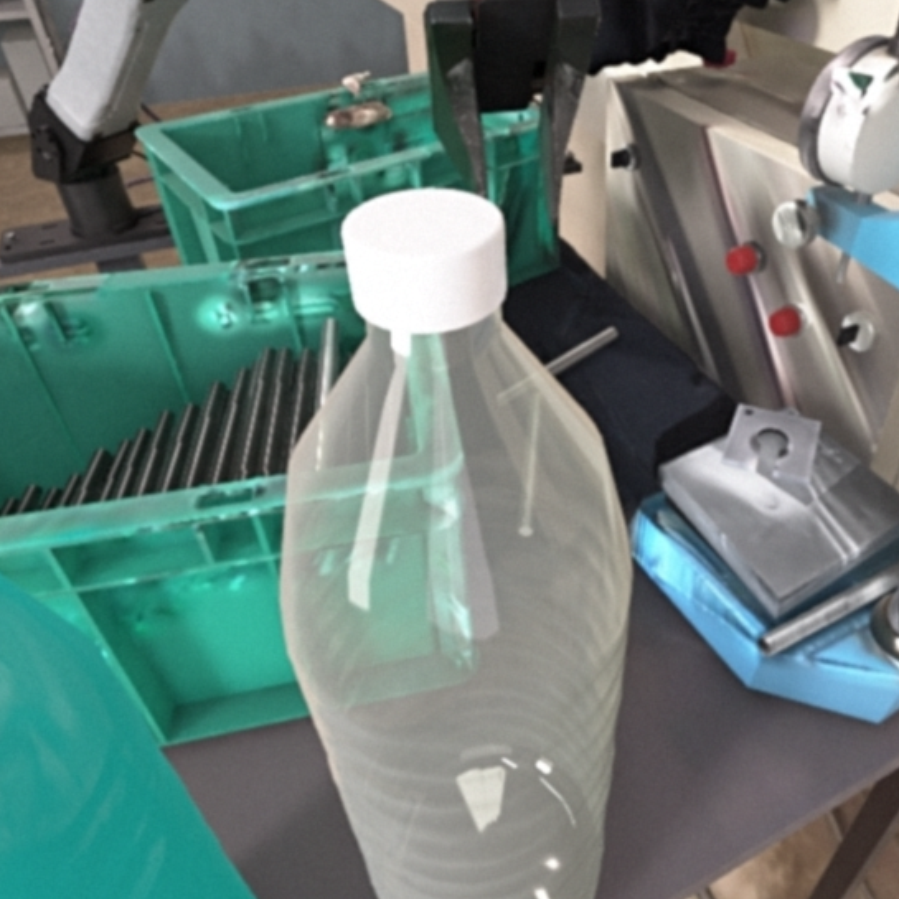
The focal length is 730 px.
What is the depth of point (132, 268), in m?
0.811
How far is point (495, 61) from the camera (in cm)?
41.4
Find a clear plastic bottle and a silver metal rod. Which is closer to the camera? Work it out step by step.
Clear plastic bottle: pixel (429, 520), depth ≈ 14.5 cm
Silver metal rod: pixel (779, 634), depth ≈ 35.1 cm
Comparison: 14.5 < 35.1
Answer: clear plastic bottle
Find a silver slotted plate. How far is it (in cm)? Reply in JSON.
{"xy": [748, 454], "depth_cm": 43.1}
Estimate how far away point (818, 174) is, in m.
0.296
